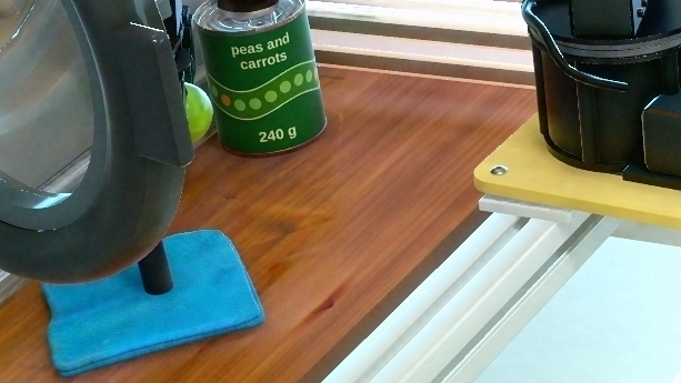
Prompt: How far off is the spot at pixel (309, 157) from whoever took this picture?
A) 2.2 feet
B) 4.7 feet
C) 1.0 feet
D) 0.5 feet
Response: B

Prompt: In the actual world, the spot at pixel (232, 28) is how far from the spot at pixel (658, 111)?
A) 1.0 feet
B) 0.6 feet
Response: A

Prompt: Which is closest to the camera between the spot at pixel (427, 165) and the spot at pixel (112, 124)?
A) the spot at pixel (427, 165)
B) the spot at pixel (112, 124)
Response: B

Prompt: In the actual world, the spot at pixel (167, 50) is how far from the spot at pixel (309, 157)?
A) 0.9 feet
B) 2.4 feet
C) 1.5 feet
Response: C

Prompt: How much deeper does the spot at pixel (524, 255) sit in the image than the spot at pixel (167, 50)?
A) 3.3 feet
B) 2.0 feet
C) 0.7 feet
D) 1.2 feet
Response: C

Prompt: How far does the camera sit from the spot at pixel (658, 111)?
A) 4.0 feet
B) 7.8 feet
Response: A

